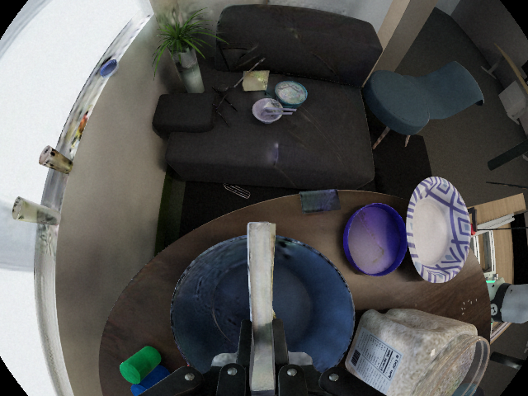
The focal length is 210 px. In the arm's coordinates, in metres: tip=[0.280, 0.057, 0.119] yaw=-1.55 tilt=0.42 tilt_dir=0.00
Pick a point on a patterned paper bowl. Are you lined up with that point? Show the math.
Patterned paper bowl: at (437, 238)
Going straight down, the gripper lands at: (262, 302)
Gap right in the picture ≈ 0.268 m
Gap up in the picture ≈ 0.053 m
Picture right, in the arm's axes = (cos(yaw), sin(yaw)) = (cos(-1.55), sin(-1.55)) = (0.021, -1.000)
Picture up, in the arm's axes = (-sin(yaw), cos(yaw)) = (1.000, 0.021)
Move = gap right × picture right + gap up × picture up = 0.268 × (0.021, -1.000) + 0.053 × (1.000, 0.021) = (0.059, -0.267) m
Target = tip + move = (0.280, 0.057) + (0.059, -0.267) = (0.339, -0.210) m
Distance to move = √(0.059² + (-0.267)²) = 0.273 m
Lined up (within 0.02 m)? 0.273 ≥ 0.02, so no
